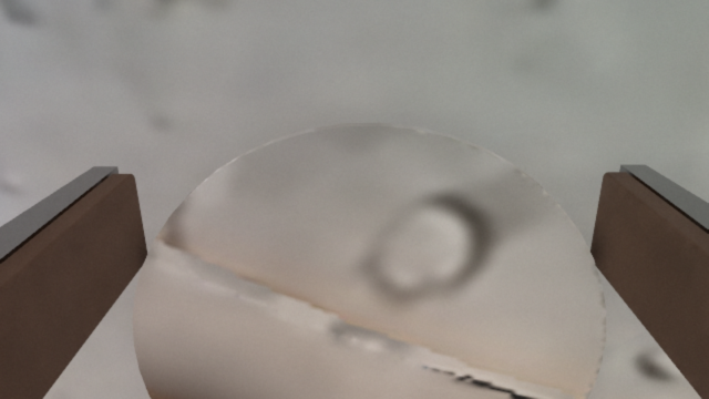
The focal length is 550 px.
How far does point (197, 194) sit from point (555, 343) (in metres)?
0.06

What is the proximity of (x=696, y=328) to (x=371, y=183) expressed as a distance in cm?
4.4

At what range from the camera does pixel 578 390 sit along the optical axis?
0.317ft

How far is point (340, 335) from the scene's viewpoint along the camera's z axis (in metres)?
0.09

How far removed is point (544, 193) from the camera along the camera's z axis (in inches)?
3.26

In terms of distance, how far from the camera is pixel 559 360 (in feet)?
0.31

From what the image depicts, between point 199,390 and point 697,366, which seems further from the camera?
point 199,390

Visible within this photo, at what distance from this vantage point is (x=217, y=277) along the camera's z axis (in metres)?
0.09

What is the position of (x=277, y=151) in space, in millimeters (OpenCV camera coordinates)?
(-11, -7, 81)

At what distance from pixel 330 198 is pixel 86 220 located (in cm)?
3.3

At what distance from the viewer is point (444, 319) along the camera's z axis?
0.09m

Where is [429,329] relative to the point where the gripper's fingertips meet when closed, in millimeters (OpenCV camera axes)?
(10, 19, 2)

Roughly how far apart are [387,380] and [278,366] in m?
0.02

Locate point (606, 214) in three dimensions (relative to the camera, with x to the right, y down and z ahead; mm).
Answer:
(38, 2, 83)

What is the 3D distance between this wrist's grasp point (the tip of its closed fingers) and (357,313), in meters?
0.02

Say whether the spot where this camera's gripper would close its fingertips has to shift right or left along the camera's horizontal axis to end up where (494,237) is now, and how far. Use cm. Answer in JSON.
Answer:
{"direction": "right", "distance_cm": 2.0}

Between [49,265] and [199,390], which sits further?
[199,390]

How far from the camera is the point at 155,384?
97 millimetres

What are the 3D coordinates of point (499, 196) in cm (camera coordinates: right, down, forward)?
(2.2, 0.0, 8.3)

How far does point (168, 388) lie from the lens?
98mm

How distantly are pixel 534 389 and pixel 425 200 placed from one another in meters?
0.04

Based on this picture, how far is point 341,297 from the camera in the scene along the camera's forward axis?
88 mm
